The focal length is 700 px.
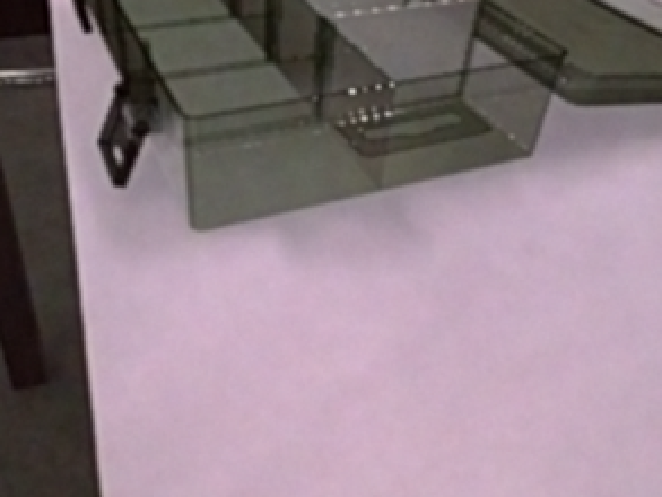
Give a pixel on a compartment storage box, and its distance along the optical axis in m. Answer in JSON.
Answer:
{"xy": [206, 19], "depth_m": 0.311}

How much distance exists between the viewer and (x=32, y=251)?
108.9 centimetres

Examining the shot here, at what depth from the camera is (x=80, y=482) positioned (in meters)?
0.823

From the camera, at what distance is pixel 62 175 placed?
4.068ft

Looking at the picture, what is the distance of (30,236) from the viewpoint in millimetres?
1115
